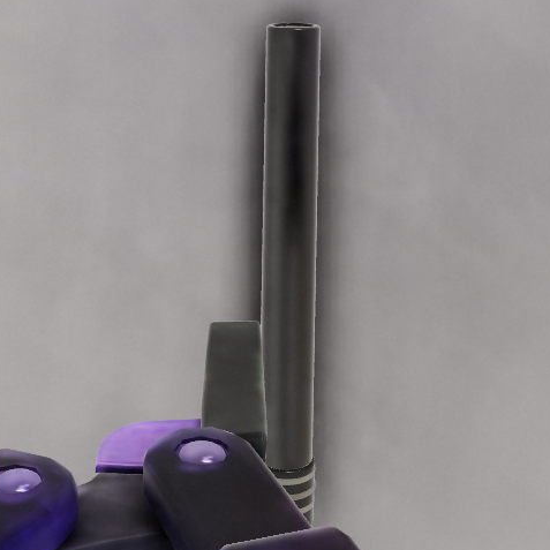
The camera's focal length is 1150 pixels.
**Question:** How far off is pixel (202,283) from the black pen near (281,377)? [mm] Number only.
**Answer:** 23

**Question:** What is the distance between the camera and pixel (193,133)? [mm] Number only.
**Answer:** 209

**Question:** Depth of the black pen near (281,377) from the viewer? [mm] Number only.
**Answer:** 214

